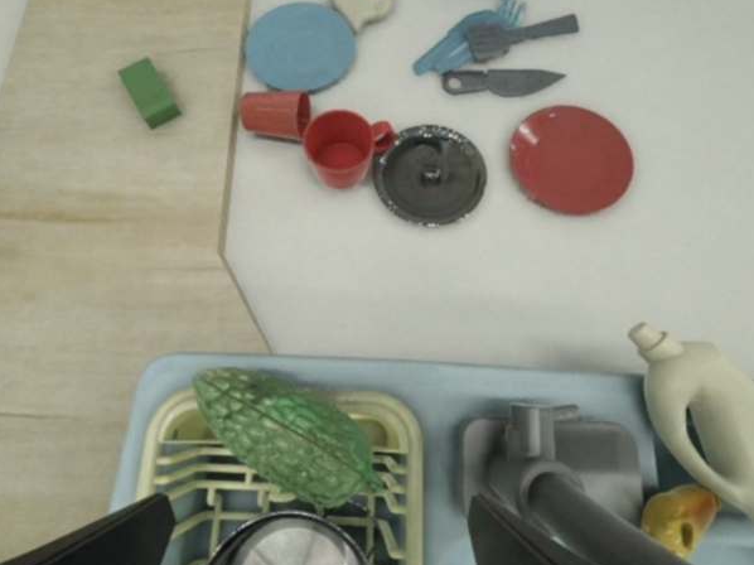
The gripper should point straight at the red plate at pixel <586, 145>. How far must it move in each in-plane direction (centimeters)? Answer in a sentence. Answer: Correction is 21.1 cm to the right and 1.1 cm up.
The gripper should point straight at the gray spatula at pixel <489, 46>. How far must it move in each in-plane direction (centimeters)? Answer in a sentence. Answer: Correction is 13.4 cm to the right and 8.6 cm up.
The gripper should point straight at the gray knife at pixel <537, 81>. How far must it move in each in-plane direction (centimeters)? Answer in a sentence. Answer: Correction is 17.6 cm to the right and 5.8 cm up.
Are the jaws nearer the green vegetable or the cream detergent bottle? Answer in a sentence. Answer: The green vegetable is nearer.
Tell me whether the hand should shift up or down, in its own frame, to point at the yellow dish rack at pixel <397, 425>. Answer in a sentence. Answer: In the gripper's own frame, pointing straight at the yellow dish rack at pixel <397, 425> requires the gripper to move down.
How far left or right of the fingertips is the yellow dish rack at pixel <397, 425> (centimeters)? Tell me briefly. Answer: Looks like 3.0 cm to the right.
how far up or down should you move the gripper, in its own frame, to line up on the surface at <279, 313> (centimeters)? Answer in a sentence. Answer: The gripper's vertical error to the surface at <279, 313>, expressed in its own frame, is 9.8 cm down.
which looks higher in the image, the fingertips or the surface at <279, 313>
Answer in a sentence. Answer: In the image, the surface at <279, 313> appears higher than the fingertips.
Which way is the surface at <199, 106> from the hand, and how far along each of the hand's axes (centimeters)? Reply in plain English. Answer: To get to the surface at <199, 106>: 13.3 cm to the left, 3.9 cm up and 35.1 cm forward.
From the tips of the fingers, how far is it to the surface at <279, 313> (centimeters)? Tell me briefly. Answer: Close to 25.0 cm.
